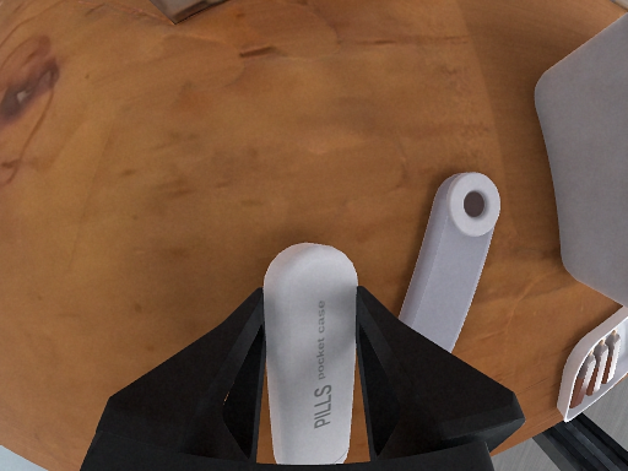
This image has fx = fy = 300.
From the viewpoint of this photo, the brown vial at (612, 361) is 14.0 centimetres away.
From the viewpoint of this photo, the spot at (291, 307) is 9.7 centimetres away.
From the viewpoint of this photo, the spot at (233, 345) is 6.8 centimetres away.
